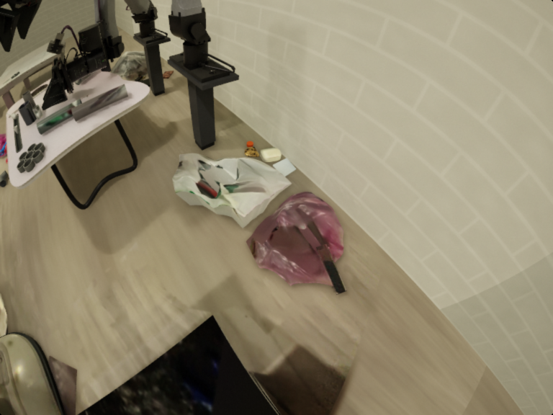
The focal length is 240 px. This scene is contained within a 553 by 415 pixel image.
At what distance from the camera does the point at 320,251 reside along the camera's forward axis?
0.547 metres

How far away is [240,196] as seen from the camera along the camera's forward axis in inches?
21.07

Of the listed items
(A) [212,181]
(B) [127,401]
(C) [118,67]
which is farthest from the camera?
(C) [118,67]

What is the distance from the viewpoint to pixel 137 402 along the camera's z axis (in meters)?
0.152

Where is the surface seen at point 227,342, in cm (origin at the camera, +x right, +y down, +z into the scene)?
(-4.9, 13.5, 20.8)

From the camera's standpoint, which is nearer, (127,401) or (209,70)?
(127,401)

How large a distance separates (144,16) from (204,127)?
526 millimetres

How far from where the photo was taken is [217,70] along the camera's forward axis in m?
0.477

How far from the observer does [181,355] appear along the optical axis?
0.192 metres

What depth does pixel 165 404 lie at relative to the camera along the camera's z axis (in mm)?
159

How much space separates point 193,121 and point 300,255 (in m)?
0.493

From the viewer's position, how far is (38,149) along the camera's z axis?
301 mm

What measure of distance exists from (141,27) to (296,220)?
900mm

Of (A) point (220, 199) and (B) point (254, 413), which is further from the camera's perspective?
(A) point (220, 199)

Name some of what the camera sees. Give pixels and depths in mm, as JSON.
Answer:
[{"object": "purple-brown paper", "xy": [63, 372], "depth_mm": 290}, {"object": "flat black bar", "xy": [330, 269], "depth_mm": 525}, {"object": "cream-white block", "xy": [266, 154], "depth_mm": 718}, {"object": "pipe", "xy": [122, 91], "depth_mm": 408}, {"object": "purple plastic bag", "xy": [292, 235], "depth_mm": 559}]

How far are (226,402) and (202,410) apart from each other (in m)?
0.026

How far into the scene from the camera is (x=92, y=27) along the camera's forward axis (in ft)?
1.070

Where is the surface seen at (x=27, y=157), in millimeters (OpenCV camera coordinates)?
(-522, -105, 292)
